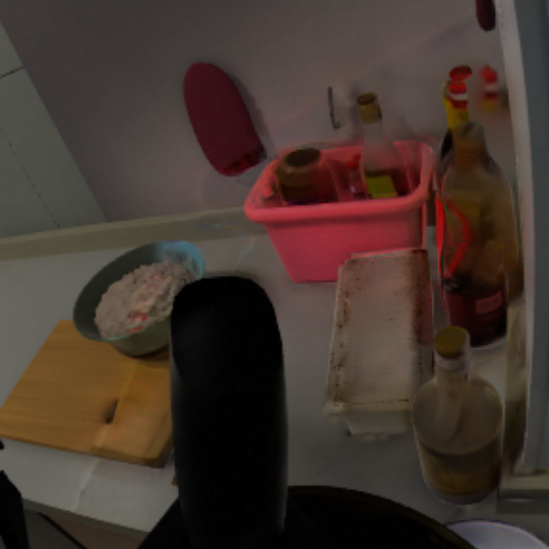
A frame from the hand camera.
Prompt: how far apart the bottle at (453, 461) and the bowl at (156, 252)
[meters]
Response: 0.596 metres

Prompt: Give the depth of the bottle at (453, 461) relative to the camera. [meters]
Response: 0.480 metres

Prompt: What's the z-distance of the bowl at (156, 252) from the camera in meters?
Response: 0.911 metres

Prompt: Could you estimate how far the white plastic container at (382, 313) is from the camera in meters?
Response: 0.686 metres

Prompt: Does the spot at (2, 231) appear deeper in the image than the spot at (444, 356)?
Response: yes

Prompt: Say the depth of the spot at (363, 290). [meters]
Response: 0.728 metres

